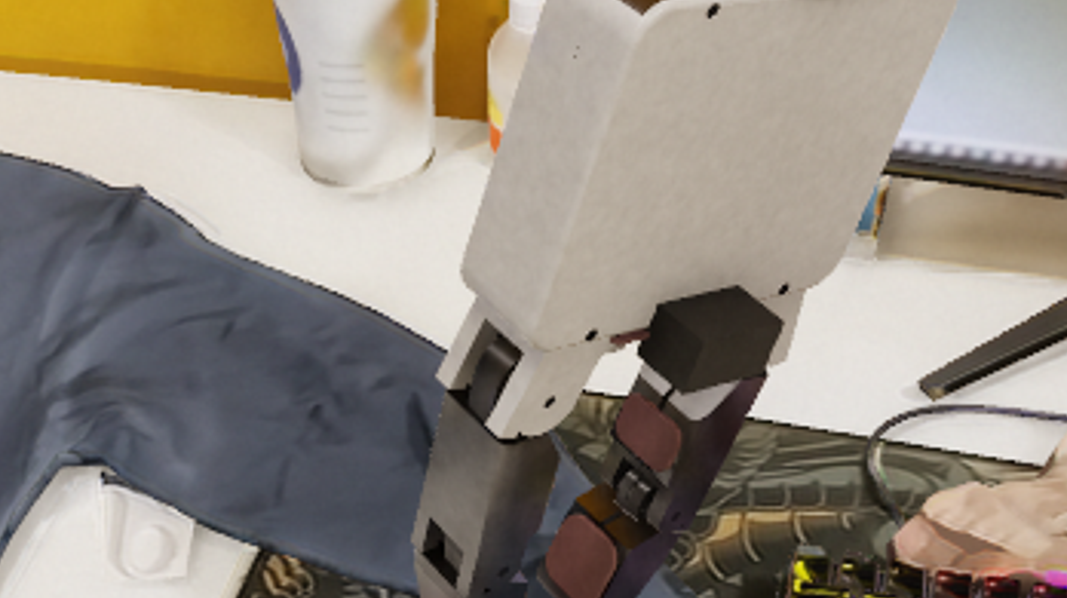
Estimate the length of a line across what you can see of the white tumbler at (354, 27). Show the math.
Physical span: about 8.4 cm
Endpoints: (279, 27), (434, 27)
Span in the image = 434 - 279 = 155 px
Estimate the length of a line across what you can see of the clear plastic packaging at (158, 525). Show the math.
Physical span: about 4.4 cm
Endpoints: (101, 527), (192, 524)
Span in the image = sqrt((192 - 101)^2 + (527 - 524)^2) = 91 px
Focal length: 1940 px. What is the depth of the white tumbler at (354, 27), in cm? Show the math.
Depth = focal length * physical span / span in the image = 1940 * 8.4 / 155 = 105.1 cm
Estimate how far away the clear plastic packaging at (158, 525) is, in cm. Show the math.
Depth = focal length * physical span / span in the image = 1940 * 4.4 / 91 = 93.8 cm
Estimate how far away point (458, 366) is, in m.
0.660
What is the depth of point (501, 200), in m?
0.617
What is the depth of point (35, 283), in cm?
105.2
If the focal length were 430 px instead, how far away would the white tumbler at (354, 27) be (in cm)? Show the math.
Depth = focal length * physical span / span in the image = 430 * 8.4 / 155 = 23.3 cm
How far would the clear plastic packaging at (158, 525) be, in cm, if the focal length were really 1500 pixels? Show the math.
Depth = focal length * physical span / span in the image = 1500 * 4.4 / 91 = 72.5 cm
